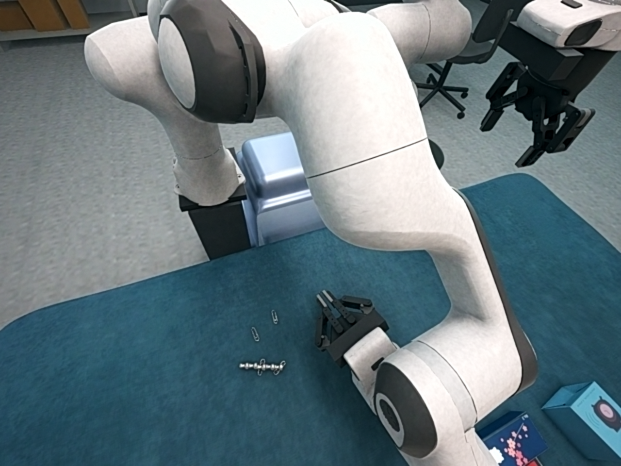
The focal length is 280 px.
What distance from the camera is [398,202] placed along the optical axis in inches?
8.40

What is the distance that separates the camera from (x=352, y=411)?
50.1 centimetres

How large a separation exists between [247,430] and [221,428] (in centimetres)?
4.3

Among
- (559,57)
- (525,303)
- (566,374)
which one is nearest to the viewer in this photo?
(559,57)

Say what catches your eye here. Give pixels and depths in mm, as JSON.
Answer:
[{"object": "light blue box", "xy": [602, 424], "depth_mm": 453}]

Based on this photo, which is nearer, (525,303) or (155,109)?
(155,109)

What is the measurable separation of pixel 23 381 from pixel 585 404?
96.2cm

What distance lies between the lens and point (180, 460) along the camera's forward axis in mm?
449

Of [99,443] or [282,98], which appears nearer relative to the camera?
[282,98]

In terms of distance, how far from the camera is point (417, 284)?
654 millimetres

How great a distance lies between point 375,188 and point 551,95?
0.349 m

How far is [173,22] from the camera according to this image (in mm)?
216

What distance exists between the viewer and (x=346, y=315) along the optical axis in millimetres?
499

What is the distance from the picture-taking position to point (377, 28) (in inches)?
7.90

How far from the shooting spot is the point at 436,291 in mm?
645

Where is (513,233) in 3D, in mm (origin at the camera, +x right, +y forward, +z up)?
(544, 759, -1)

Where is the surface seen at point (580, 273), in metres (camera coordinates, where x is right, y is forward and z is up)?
(0.668, 0.699, -0.099)

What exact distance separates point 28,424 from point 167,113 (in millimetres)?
573
